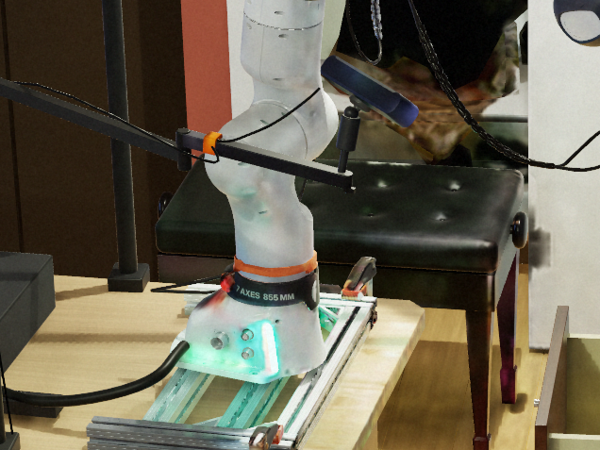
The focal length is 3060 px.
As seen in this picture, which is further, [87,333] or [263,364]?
[87,333]

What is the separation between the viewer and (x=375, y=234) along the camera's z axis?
18.229 feet

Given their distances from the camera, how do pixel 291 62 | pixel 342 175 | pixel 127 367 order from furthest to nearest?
pixel 127 367, pixel 291 62, pixel 342 175

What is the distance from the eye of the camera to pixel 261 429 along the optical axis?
4.140 metres

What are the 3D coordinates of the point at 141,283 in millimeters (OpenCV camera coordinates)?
(-247, 91, 4760)

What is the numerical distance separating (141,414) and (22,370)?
0.800 ft

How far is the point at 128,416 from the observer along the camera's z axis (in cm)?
435.7

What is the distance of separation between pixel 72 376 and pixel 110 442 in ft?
0.837

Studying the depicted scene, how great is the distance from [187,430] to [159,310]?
49.5 centimetres

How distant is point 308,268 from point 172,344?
25.0 cm

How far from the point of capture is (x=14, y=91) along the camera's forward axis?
3.940 m

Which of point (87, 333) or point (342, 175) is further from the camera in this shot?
point (87, 333)

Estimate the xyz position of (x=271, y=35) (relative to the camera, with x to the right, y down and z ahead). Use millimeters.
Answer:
(-39, -257, 4143)

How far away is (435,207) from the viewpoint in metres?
5.658

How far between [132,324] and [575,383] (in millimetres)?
817

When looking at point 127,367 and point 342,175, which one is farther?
point 127,367

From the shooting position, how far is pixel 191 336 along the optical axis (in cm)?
437.3

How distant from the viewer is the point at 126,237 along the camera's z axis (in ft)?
15.577

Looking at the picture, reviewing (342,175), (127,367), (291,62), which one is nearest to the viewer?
(342,175)

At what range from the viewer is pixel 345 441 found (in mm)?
4261

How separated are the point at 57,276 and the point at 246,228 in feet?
2.105

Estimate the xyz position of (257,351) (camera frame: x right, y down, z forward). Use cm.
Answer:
(-6.1, 17.9, 433.7)

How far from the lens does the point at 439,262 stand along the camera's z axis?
18.174 feet
